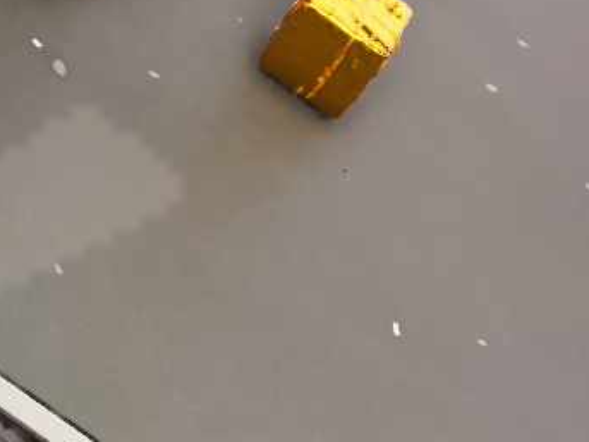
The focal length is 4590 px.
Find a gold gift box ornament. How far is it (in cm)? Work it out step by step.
Location: (323, 59)
Edge pixels: (290, 8), (382, 66)
Size in pixels = √((382 − 290)² + (66 − 8)²) = 109 px
Real size ≈ 3.6 cm
Distance from the camera = focal length × real size ÷ size in pixels = 4590 × 3.6 ÷ 109 = 151.6 cm
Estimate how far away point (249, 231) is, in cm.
144.0
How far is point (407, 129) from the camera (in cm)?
152.0
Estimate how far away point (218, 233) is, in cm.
143.2
